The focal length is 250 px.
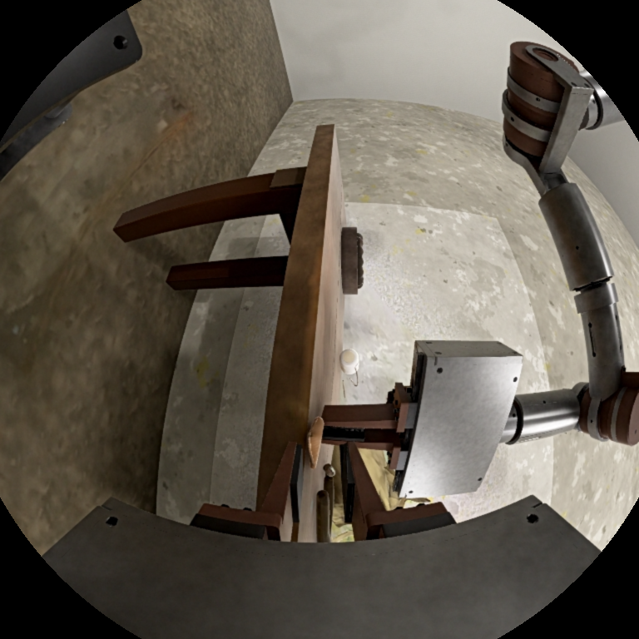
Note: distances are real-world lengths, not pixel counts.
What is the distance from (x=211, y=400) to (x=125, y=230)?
1.495ft

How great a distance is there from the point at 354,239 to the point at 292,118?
5.233 feet

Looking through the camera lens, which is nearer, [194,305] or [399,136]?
[194,305]

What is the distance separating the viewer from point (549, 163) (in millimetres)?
141

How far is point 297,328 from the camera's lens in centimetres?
19.5

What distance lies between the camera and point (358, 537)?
0.07m

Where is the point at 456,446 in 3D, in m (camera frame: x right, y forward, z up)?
(0.111, 0.166, -0.103)

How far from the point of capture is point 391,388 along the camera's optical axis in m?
0.56

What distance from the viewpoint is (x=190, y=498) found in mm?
466

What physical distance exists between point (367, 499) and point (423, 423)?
0.361 ft

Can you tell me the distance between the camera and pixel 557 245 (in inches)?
6.45

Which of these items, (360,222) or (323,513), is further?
(360,222)

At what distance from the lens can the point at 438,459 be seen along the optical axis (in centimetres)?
17.1

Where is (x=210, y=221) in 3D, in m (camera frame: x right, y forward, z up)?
(-0.189, 0.388, 0.170)

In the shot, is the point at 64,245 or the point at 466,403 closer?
the point at 466,403

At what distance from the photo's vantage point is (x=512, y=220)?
2.587ft

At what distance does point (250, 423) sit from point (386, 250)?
2.058 ft
